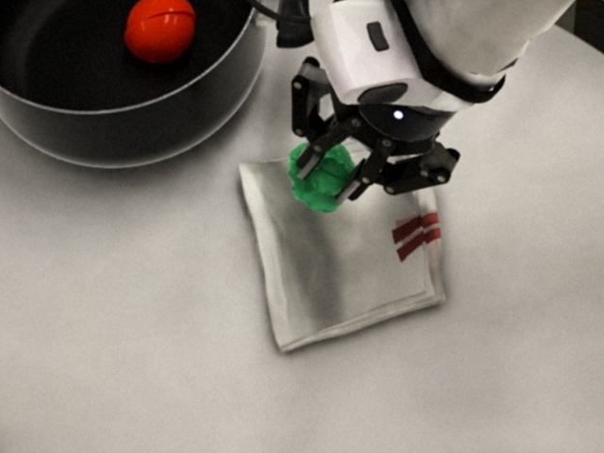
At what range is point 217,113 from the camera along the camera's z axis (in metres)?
1.316

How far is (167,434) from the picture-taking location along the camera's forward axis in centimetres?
123.4

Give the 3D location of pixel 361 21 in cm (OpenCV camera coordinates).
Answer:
(3.7, -12.9, 104.9)

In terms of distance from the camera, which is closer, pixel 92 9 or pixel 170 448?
pixel 170 448

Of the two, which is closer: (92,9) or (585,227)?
(585,227)

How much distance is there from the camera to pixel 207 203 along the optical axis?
4.370ft

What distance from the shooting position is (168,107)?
1271 mm

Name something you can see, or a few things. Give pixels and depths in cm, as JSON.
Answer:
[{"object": "toy tomato", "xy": [172, 28], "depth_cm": 136.5}]

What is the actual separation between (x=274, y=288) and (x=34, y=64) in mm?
309

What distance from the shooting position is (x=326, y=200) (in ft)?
4.119

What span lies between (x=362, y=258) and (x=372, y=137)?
143 mm

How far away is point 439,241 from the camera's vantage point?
1.288 m

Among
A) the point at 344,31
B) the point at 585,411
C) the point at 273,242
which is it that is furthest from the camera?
the point at 273,242

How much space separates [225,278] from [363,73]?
310 mm

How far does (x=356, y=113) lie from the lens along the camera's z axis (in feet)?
3.762

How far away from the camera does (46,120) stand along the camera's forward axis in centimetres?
127.9

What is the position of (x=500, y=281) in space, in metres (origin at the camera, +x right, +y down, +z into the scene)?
(0.151, 0.042, 1.275)

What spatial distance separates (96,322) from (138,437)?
0.104 m
